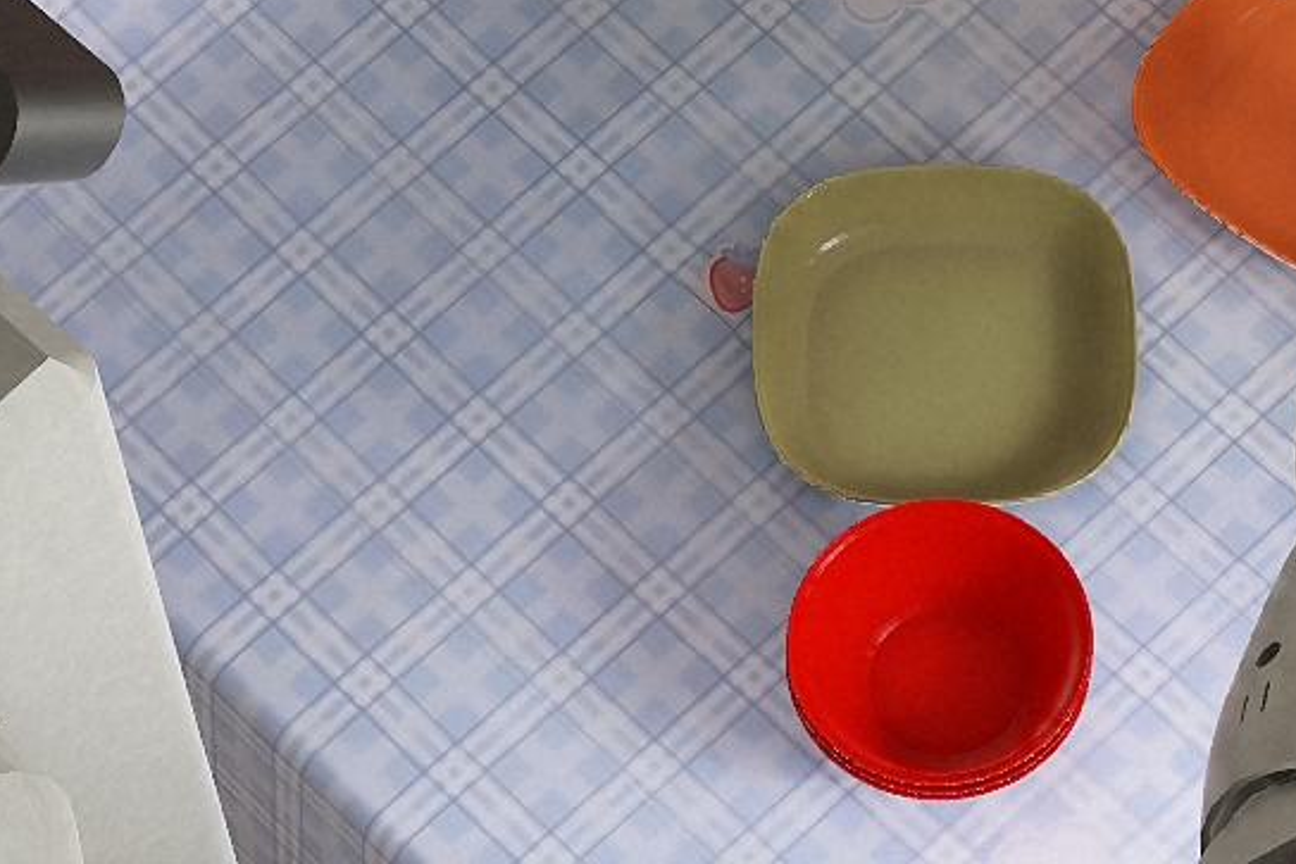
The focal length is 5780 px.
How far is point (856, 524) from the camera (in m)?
2.12
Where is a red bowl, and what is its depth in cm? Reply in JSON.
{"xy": [956, 672], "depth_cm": 213.4}
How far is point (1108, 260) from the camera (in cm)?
221.3
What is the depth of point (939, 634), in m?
2.14
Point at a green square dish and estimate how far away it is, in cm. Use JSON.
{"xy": [882, 391], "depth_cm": 221.1}
